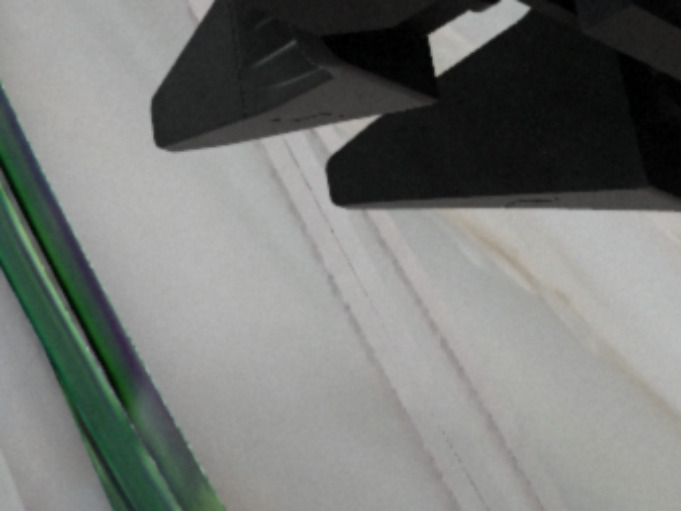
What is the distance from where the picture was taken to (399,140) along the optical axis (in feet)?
1.306

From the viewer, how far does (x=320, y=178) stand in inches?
20.26

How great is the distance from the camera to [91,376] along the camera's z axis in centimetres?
37.0

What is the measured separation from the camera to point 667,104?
14.46 inches

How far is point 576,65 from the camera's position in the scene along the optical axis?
37.7cm

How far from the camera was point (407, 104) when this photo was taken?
1.057ft

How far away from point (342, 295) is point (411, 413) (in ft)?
0.119

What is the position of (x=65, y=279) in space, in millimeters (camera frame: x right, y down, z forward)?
(-54, 5, 397)

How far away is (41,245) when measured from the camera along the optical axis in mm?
403

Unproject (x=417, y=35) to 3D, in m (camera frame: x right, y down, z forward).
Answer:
(0.012, -0.035, 0.318)

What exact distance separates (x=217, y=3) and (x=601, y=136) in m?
0.076

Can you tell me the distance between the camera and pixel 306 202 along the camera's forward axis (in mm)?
499

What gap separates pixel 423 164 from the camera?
1.289ft

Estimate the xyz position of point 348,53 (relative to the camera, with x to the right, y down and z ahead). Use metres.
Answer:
(0.001, -0.031, 0.306)
